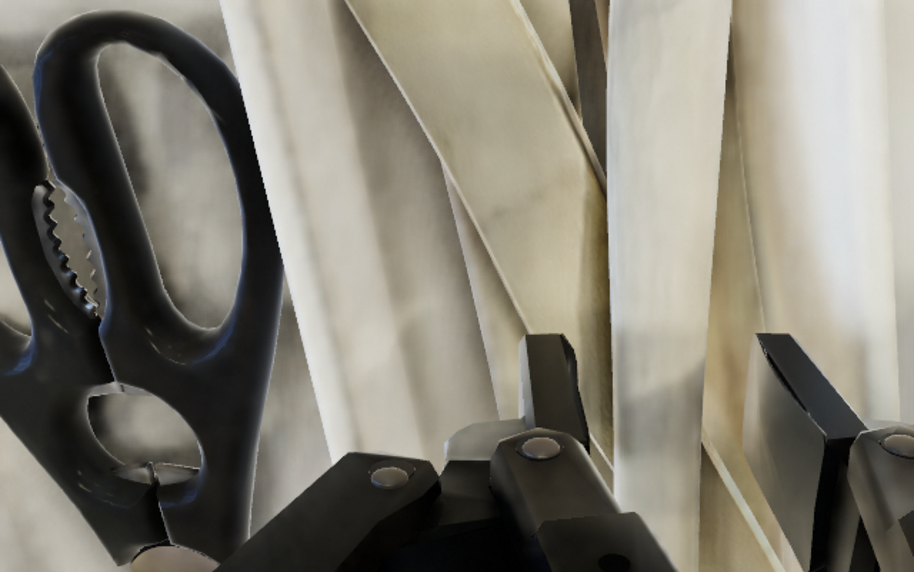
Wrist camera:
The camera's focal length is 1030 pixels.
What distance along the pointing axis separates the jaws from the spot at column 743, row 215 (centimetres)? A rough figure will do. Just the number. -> 4
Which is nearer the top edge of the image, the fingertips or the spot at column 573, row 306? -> The spot at column 573, row 306.
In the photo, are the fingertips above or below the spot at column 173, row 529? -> Above.
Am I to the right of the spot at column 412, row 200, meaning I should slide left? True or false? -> True.
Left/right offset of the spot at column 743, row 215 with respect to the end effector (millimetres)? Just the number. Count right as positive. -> 23
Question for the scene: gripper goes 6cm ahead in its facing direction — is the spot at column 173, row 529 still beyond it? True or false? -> False.
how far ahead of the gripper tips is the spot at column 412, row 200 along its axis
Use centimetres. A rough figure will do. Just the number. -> 4
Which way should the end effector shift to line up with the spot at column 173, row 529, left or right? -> left
